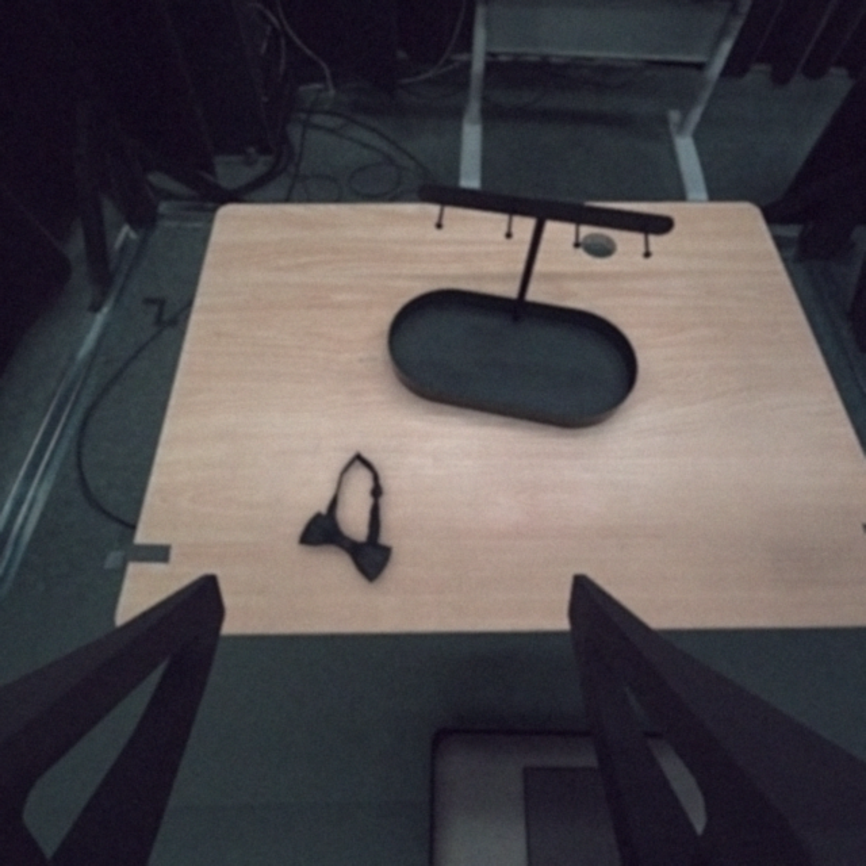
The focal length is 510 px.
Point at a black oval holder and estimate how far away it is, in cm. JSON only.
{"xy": [463, 368], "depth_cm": 62.9}
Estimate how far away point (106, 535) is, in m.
1.18
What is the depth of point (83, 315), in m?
1.45
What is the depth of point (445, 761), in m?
0.82
